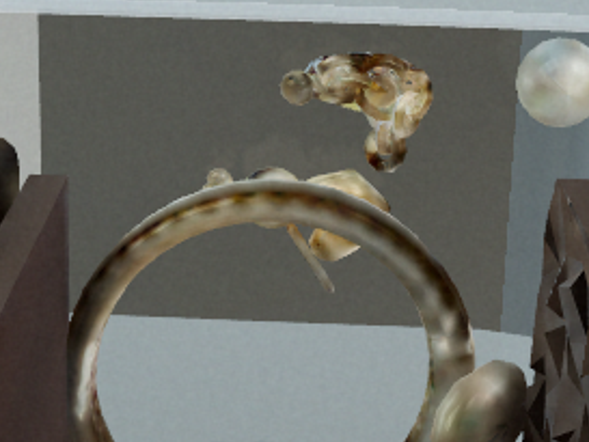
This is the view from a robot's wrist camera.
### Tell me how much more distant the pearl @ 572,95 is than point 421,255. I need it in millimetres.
Something like 79 millimetres.

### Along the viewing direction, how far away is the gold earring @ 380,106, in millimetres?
It's 165 millimetres away.

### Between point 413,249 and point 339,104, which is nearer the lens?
Point 413,249, it seems.

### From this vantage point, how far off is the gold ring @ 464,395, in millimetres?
It's roughly 80 millimetres from the lens.

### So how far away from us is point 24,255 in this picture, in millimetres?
About 69 millimetres.

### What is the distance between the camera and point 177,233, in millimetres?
Roughly 80 millimetres.

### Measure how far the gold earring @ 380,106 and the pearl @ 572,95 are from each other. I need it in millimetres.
They're about 20 millimetres apart.

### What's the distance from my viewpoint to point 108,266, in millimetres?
Its depth is about 81 millimetres.

